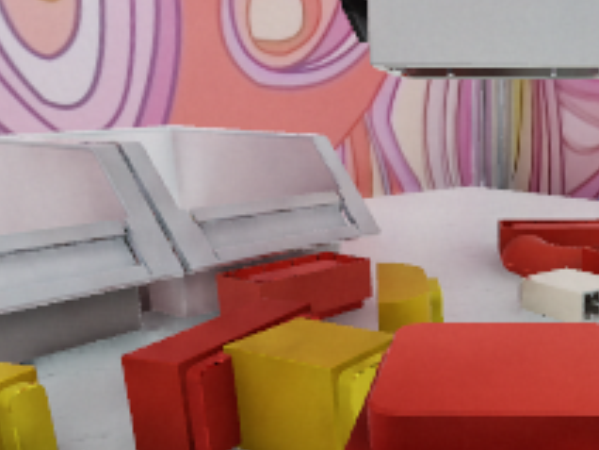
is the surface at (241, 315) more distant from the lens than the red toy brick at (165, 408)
yes

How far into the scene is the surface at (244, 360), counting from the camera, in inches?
8.3 inches

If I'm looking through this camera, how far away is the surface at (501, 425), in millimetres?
61 millimetres

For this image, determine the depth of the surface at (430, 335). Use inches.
3.3 inches

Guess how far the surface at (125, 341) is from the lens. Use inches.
13.2 inches

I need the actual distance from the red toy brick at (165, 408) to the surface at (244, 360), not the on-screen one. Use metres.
0.024 metres

